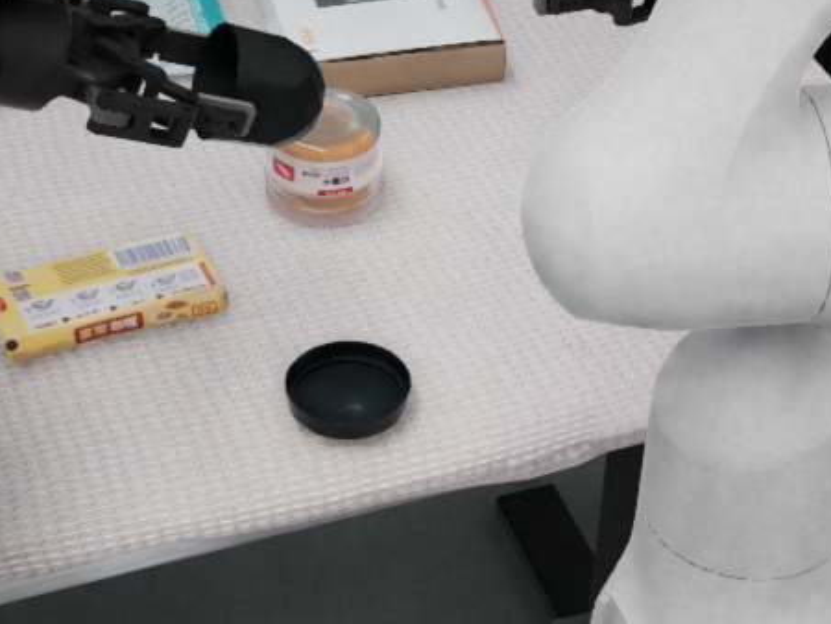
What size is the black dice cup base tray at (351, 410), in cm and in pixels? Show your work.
True span: about 8.0 cm
Edge pixels: (286, 391), (409, 391)
Span in the image = 409 - 286 = 123 px
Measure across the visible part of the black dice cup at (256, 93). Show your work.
True span: about 7.1 cm
Edge pixels: (248, 145), (267, 33)
Span in the image = sqrt((267 - 248)^2 + (145 - 33)^2) = 114 px
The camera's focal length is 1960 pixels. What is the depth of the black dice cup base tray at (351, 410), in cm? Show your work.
Depth = focal length * true span / span in the image = 1960 * 8.0 / 123 = 127.5 cm
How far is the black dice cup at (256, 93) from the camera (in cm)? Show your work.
Depth = focal length * true span / span in the image = 1960 * 7.1 / 114 = 122.1 cm
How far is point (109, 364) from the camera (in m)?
1.29
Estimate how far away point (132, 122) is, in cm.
113.3
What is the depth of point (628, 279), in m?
0.85
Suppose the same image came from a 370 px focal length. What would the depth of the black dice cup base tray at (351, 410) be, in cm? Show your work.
Depth = focal length * true span / span in the image = 370 * 8.0 / 123 = 24.1 cm
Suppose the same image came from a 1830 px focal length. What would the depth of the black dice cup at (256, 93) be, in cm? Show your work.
Depth = focal length * true span / span in the image = 1830 * 7.1 / 114 = 114.0 cm
